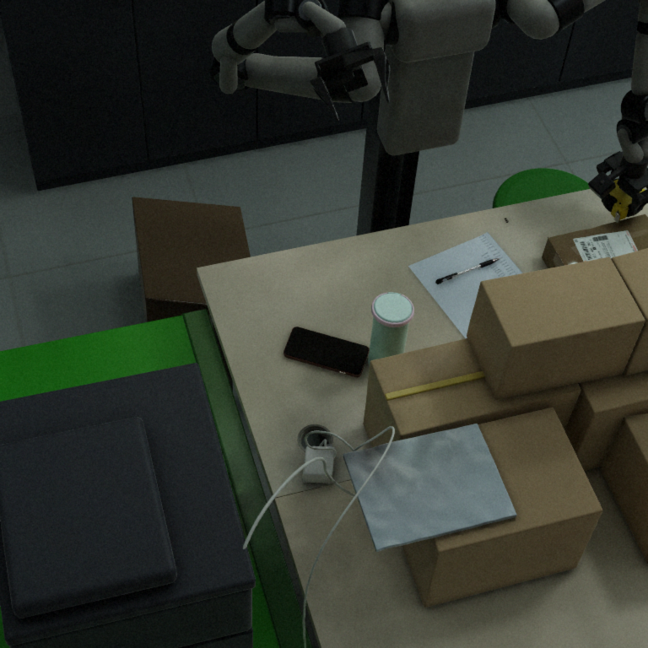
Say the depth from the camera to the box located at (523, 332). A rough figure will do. 207 cm, roughly.
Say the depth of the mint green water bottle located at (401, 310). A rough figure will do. 234 cm, roughly.
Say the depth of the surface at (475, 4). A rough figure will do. 229 cm, roughly.
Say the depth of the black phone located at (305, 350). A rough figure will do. 250 cm, roughly.
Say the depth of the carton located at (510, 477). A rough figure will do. 209 cm, roughly.
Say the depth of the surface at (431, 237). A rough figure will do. 272 cm, roughly.
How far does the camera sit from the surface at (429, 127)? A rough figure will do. Estimated at 255 cm.
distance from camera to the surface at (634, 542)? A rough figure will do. 228 cm, roughly.
